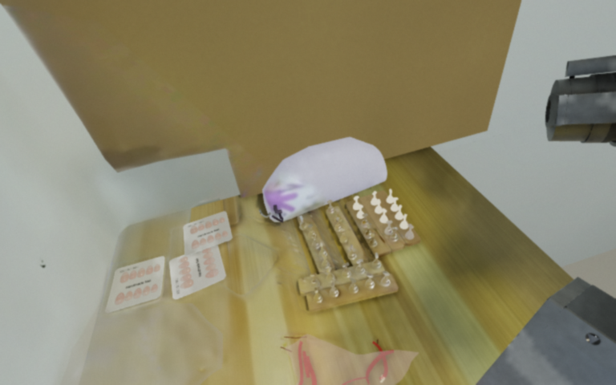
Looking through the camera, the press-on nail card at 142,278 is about 46 cm away.
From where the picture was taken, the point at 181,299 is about 42 cm away.
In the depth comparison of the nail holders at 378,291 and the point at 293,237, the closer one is the nail holders at 378,291.
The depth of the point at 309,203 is 48 cm.
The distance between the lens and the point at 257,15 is 39 cm.
